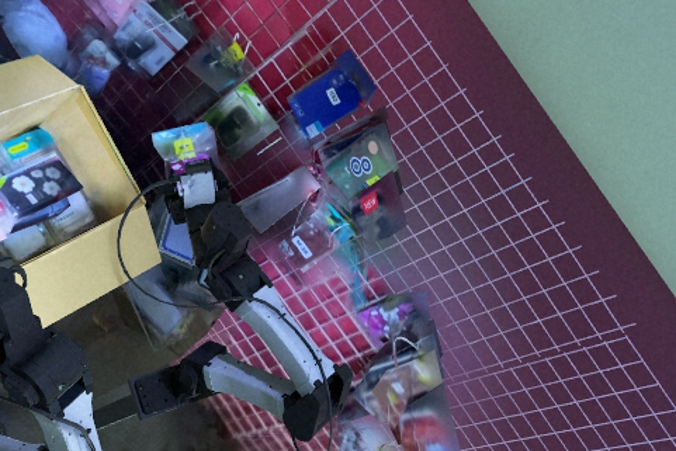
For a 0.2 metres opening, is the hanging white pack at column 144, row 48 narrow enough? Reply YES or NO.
YES

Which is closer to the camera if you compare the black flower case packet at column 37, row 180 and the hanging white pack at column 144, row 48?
The black flower case packet.

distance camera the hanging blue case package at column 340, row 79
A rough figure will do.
I'd estimate 1.5 metres.

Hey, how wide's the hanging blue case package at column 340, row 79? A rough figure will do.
Roughly 0.1 metres.

